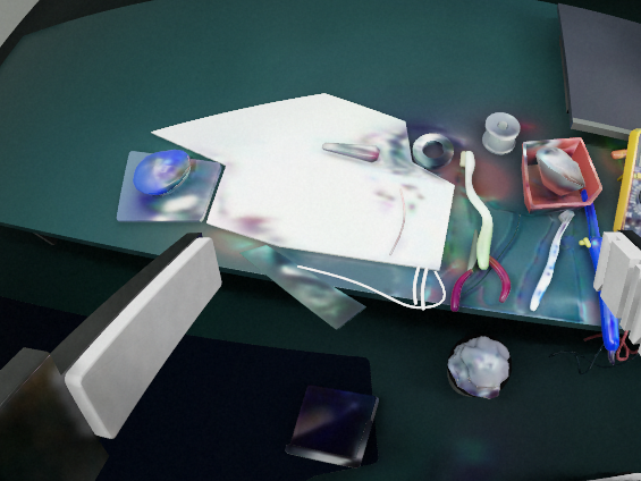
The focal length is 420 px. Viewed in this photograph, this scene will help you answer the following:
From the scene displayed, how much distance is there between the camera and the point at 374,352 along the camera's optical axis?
1.26m

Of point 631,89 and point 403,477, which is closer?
point 631,89

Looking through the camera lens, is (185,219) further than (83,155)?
No

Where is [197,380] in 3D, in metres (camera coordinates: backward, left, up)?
(-1.344, 0.432, -0.463)

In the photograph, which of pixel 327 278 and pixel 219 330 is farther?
pixel 219 330

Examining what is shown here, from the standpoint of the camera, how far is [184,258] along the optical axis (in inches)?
2.95

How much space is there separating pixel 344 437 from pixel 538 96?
0.99 meters

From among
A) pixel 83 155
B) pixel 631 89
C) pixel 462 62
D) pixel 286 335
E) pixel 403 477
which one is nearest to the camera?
pixel 631 89

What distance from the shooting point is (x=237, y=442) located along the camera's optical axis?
122.9 cm

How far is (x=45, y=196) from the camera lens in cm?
88.4

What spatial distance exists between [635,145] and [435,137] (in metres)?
0.34

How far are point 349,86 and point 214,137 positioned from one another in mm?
284

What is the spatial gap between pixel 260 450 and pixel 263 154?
927 millimetres

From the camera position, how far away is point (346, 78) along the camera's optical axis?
808 mm

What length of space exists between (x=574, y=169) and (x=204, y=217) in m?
0.63

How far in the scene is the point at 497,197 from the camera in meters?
0.63

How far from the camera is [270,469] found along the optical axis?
117.4 centimetres

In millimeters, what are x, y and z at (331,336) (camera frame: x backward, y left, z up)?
(-1309, -32, -303)

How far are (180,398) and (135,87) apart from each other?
981 mm

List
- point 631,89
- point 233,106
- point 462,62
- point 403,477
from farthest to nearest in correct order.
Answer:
point 403,477 > point 233,106 > point 462,62 > point 631,89

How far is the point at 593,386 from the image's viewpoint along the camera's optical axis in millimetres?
1044

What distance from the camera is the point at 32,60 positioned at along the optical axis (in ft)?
4.11

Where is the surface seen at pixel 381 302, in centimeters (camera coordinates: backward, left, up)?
(-131.9, -19.4, -19.7)
